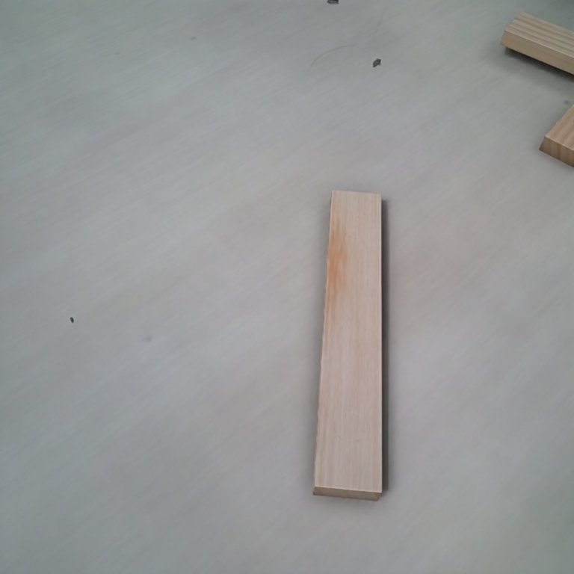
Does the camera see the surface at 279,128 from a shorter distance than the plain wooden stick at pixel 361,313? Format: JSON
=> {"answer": false}
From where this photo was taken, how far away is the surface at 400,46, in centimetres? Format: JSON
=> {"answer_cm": 29.3}
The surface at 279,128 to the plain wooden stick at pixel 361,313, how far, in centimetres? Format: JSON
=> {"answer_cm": 9.5}
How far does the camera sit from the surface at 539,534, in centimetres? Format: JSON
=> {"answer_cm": 17.0}
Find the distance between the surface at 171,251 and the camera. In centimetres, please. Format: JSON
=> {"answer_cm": 22.0}
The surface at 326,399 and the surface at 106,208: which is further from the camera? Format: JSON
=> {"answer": "surface at 106,208"}
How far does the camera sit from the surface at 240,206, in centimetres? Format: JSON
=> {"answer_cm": 23.3}
